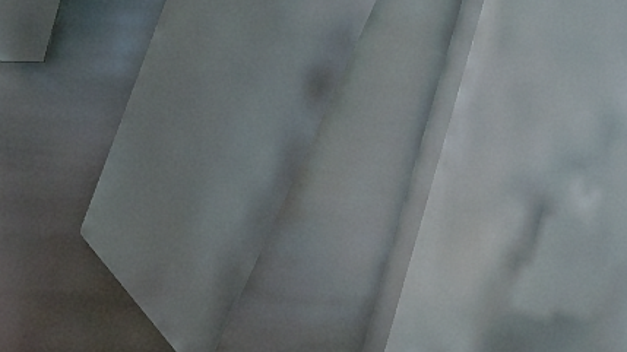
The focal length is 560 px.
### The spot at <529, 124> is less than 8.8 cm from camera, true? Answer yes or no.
no

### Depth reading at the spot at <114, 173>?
18.4 cm

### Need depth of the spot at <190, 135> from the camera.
18.6 cm

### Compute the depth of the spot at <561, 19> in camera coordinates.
17.9 cm

